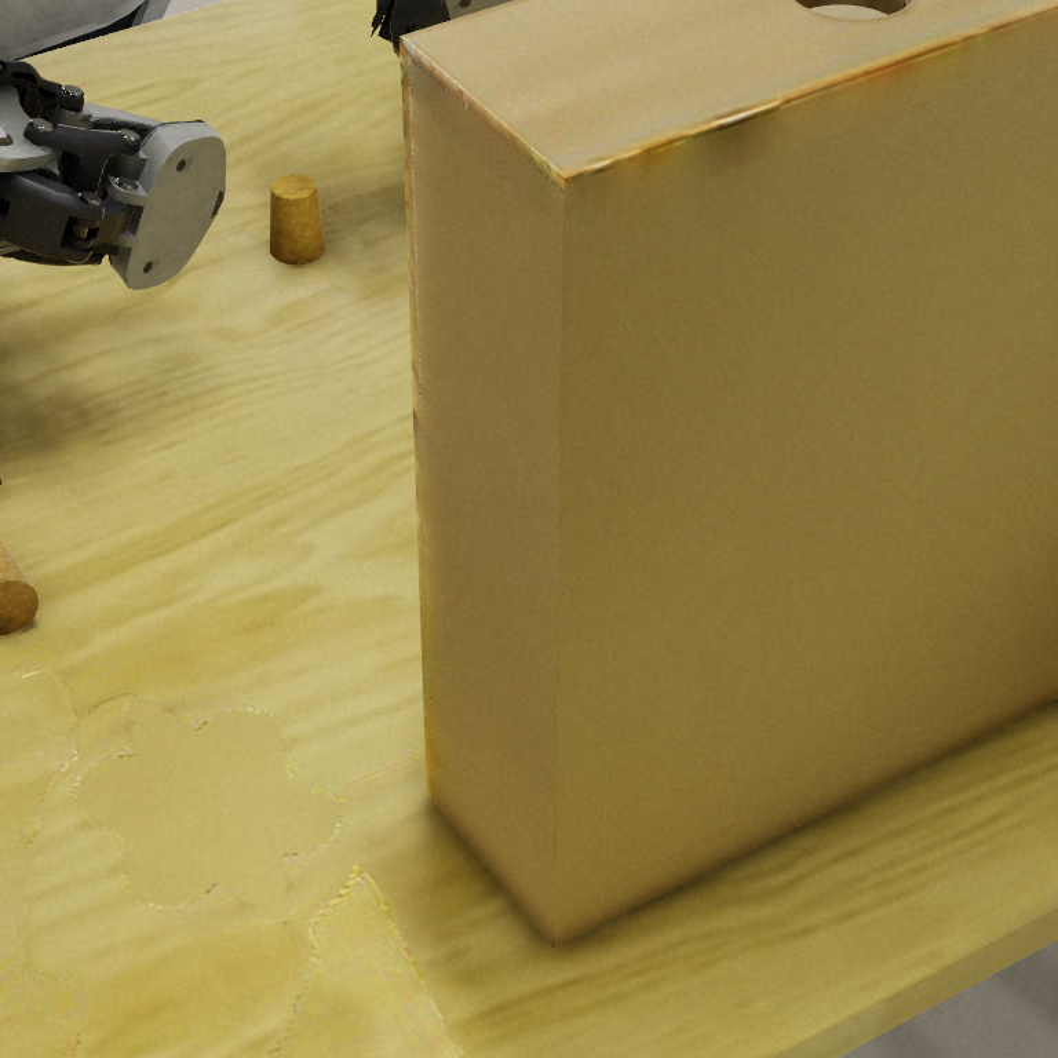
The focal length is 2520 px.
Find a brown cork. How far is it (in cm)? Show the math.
Position in the image: (298, 223)
Opposite edges: (298, 173), (298, 264)
Apparent size = 264 - 173 = 91 px
True size ≈ 3.6 cm
Depth = focal length * true size / apparent size = 2520 * 3.6 / 91 = 99.7 cm
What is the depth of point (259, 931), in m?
0.743
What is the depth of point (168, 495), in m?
0.892
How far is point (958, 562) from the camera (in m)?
0.739
